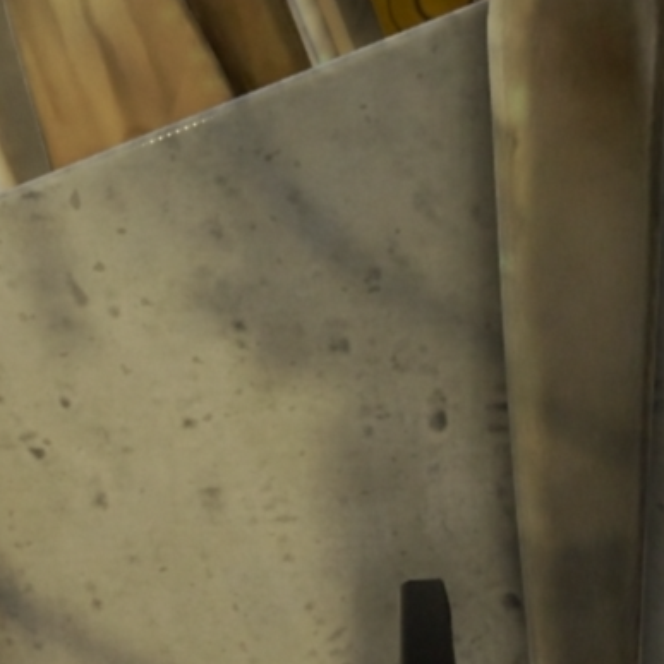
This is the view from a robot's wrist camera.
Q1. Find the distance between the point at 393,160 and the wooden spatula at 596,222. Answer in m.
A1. Roughly 0.034 metres in a straight line.

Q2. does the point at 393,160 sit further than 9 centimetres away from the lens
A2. Yes

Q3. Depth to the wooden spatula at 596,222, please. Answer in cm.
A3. Roughly 15.6 centimetres from the viewpoint.

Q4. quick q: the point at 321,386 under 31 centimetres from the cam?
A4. Yes

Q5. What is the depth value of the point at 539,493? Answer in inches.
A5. Estimated at 6.6 inches.

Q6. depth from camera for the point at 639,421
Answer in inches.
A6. 6.5 inches from the camera.

